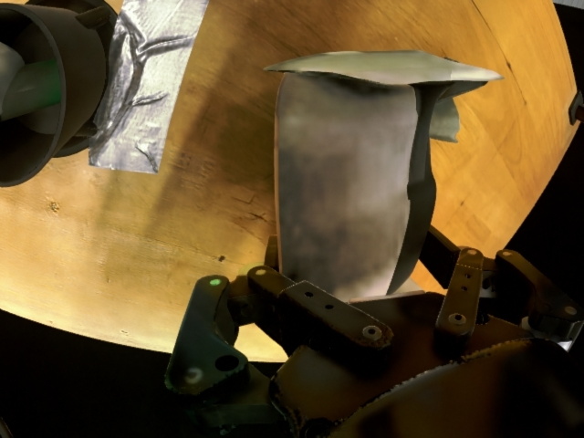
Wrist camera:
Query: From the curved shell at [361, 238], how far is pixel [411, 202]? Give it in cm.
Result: 3.1 centimeters
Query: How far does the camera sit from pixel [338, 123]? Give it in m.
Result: 0.098 meters
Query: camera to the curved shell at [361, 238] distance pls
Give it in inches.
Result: 4.5 inches
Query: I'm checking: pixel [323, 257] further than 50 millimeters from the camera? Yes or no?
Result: Yes
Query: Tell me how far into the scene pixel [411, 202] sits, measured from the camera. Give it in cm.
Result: 12.2 centimeters
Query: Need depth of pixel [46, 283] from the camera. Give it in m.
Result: 0.182 meters
